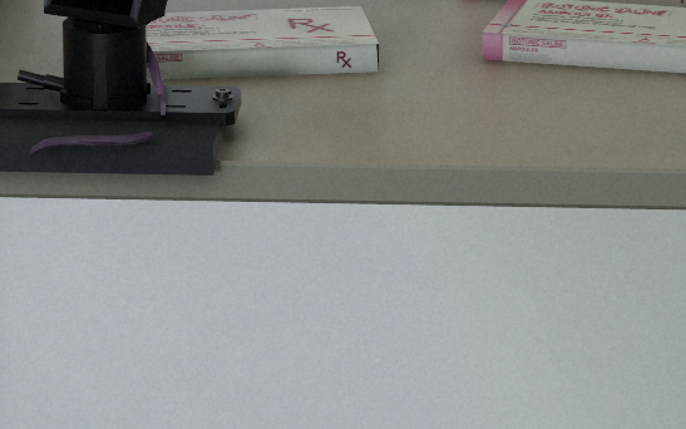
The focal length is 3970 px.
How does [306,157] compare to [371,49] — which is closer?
[306,157]

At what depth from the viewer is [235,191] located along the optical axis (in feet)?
9.55

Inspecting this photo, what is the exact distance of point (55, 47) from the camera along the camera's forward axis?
319.5cm

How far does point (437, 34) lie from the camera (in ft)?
10.59

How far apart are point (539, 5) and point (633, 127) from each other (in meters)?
0.27

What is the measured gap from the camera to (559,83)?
309.4 cm

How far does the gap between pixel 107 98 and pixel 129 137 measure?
3.02 inches

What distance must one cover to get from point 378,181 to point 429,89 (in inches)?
7.72

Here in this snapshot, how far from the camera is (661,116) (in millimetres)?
3011

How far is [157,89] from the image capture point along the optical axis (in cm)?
293.9

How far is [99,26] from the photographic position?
293.2 cm

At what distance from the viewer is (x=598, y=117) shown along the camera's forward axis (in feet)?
9.87

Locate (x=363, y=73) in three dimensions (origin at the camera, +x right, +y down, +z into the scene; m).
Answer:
(0.016, -0.111, 3.122)

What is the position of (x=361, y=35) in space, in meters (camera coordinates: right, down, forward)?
(0.015, -0.141, 3.137)

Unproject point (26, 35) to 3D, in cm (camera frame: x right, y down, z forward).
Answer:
(-25.7, -14.5, 322.7)

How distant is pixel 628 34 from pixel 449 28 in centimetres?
17.6

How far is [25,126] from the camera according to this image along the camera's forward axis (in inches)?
115.42

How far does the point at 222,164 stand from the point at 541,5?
42.4 centimetres

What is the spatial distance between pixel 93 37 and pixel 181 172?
126mm
